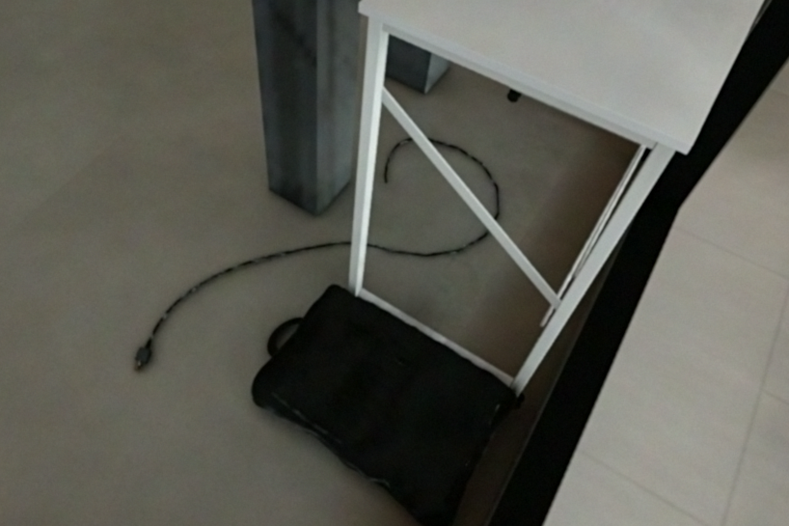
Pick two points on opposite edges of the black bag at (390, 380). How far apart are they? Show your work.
Actual span ~ 28.4 cm
Endpoints: (342, 462), (421, 331)
Apparent span = sqrt((421 - 342)**2 + (462 - 331)**2) = 153 px
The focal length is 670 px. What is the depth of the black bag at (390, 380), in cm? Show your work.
Distance = focal length * actual span / apparent span = 670 * 28.4 / 153 = 124.4 cm
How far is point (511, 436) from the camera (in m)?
1.250
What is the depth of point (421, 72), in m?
1.747
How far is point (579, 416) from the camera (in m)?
1.151
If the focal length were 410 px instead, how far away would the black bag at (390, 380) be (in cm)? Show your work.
Distance = focal length * actual span / apparent span = 410 * 28.4 / 153 = 76.1 cm
